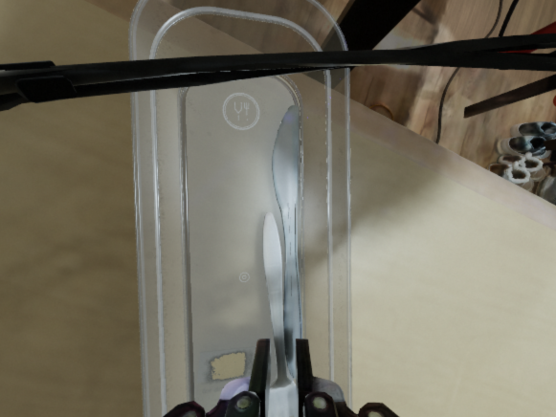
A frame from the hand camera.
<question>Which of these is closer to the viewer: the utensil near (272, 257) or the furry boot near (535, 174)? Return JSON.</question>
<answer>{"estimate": "utensil"}</answer>
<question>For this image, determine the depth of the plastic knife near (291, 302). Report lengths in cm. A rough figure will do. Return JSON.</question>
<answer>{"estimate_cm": 14}</answer>
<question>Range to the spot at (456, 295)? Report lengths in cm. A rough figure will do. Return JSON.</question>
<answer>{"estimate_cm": 18}</answer>
